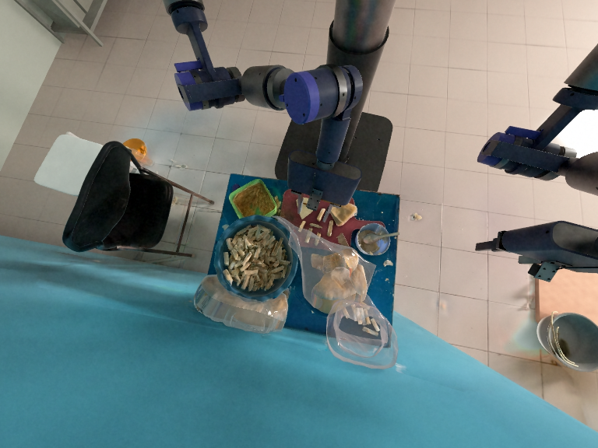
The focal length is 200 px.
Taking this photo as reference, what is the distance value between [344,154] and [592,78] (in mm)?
729

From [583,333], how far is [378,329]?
1593 mm

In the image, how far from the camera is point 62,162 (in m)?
1.131

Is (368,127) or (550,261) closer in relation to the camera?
(550,261)

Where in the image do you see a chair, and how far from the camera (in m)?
(135, 214), 1.041 m

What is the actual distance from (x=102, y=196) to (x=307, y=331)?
0.901m

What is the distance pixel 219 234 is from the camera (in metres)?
0.672

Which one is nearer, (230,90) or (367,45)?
(230,90)

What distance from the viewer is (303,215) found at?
66.3 centimetres

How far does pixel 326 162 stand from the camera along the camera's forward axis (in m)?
0.385

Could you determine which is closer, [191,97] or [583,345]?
[191,97]

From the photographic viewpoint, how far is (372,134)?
43.32 inches

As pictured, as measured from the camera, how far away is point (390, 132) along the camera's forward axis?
1.097 meters

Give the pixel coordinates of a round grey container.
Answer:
(570, 332)

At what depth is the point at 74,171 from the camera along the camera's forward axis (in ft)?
3.661

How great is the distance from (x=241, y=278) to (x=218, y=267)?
2.87 inches

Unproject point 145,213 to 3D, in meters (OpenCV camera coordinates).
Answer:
(-0.817, -0.056, 1.042)

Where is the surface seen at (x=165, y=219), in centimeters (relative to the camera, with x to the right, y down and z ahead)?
(-71.6, -2.3, 105.1)

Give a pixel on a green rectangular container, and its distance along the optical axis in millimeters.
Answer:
(251,208), 681 millimeters

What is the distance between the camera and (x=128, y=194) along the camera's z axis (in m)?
0.838
